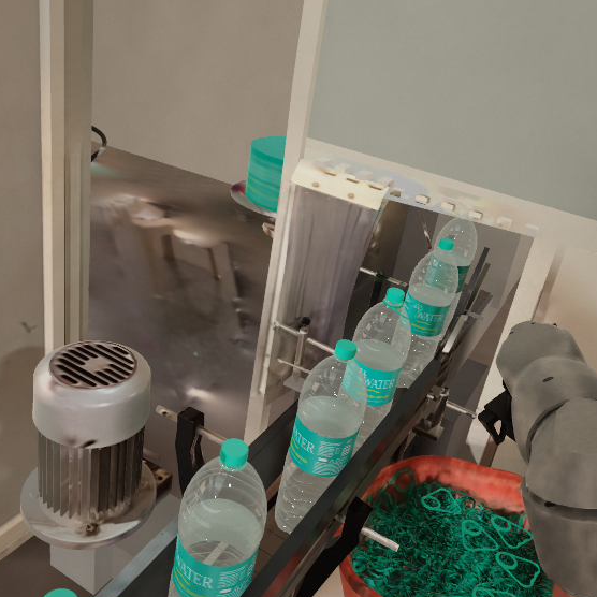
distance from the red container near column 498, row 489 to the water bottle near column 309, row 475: 39.6 cm
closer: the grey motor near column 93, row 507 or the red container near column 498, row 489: the grey motor
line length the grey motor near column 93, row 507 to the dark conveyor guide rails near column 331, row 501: 32.7 cm
